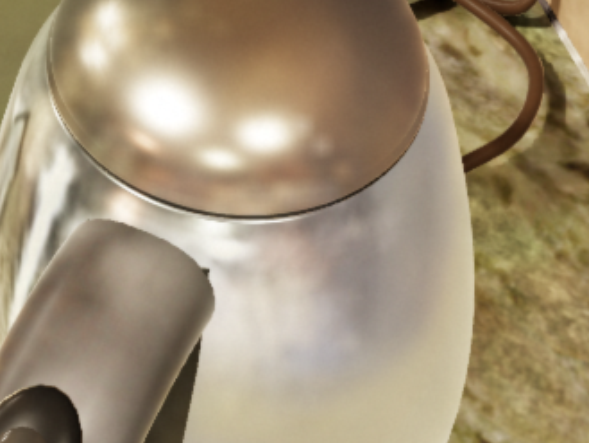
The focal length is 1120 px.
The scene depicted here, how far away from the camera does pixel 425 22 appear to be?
22.26 inches

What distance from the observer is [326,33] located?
0.23 meters

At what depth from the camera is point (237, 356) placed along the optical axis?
0.25 meters

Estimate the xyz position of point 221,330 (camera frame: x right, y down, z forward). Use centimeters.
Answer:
(-1.5, 2.3, 24.1)

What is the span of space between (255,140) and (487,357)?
269 mm

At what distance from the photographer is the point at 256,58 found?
0.22 metres

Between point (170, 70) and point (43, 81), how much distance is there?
3.7cm

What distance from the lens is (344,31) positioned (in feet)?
0.75

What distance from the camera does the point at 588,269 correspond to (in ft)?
1.61

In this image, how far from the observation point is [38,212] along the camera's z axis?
0.806ft

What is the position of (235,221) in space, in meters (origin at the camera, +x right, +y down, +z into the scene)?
(-0.012, 0.000, 0.227)

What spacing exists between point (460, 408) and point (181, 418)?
8.38 inches

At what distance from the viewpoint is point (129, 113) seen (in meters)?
0.22

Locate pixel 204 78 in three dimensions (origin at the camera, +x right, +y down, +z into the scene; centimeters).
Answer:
(-1.7, -2.7, 21.9)

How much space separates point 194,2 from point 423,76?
5.1 centimetres

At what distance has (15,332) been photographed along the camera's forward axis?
0.721 ft

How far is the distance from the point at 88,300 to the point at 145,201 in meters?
0.02
